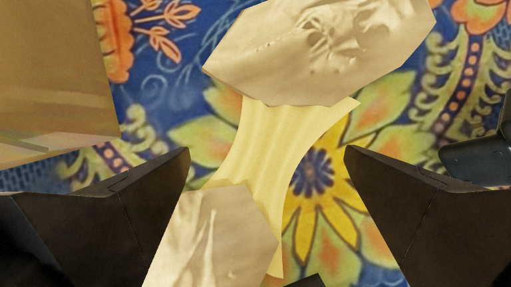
point x=279, y=36 left/right of gripper = right
forward gap from fingertips along the tool axis to point x=247, y=105 = 18.9 cm
horizontal and vertical end effector correction for point x=326, y=83 = 9.0 cm to the right, 1.1 cm up
EE vertical move in image to aim at point x=279, y=36 = up
forward distance from the gripper tips along the tool axis to point x=279, y=36 = 19.5 cm
sideways move to point x=247, y=105 = 1.7 cm to the left
